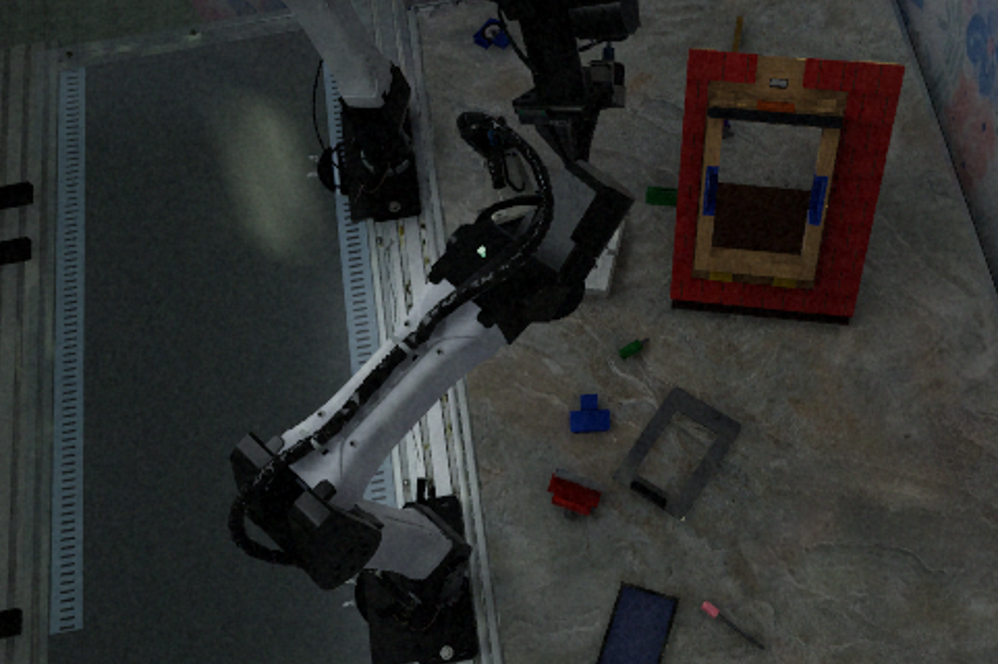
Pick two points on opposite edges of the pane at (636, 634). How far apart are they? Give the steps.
Actual size ≈ 7.0 cm
Opposite edges: (608, 626), (666, 643)
Apparent size = √((666 - 608)² + (643 - 626)²) = 60 px
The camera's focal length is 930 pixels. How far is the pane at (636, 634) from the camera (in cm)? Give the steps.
Distance from the camera = focal length · actual size / apparent size = 930 · 7.0 / 60 = 108.5 cm
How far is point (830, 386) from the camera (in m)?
1.17
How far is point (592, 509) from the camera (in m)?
1.14
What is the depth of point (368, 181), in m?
1.28
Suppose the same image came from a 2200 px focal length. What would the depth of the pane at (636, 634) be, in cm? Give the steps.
Distance from the camera = focal length · actual size / apparent size = 2200 · 7.0 / 60 = 256.7 cm
